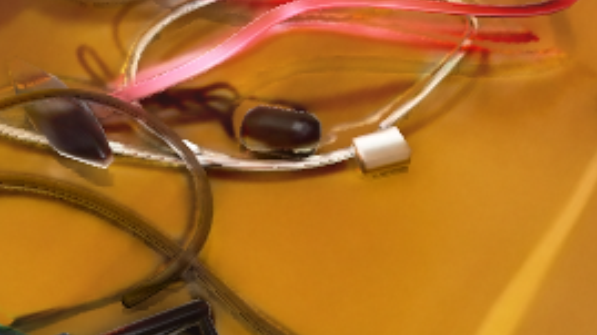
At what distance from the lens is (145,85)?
59.4 cm

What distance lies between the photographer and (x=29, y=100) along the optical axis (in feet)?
1.946

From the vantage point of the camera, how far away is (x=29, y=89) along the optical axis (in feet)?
1.992

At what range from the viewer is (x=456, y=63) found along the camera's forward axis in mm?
636

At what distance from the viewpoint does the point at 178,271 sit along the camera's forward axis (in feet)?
1.666

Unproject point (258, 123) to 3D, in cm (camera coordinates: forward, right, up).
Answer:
(57.5, -1.7, 1.9)

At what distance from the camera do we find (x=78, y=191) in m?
0.552

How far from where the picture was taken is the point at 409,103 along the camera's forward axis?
1.984 feet

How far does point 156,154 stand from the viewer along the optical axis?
1.887 feet

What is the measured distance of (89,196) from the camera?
1.803 feet
